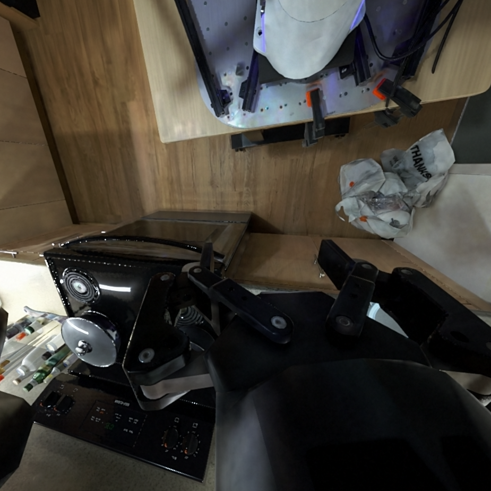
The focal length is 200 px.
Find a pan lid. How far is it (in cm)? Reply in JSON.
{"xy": [73, 330], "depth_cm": 82.3}
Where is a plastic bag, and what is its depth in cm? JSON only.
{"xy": [361, 196], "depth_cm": 102.7}
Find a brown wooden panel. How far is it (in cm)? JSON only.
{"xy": [274, 266], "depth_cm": 94.1}
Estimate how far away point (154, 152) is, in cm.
147.8
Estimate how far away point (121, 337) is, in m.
0.908
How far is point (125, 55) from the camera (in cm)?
128.8
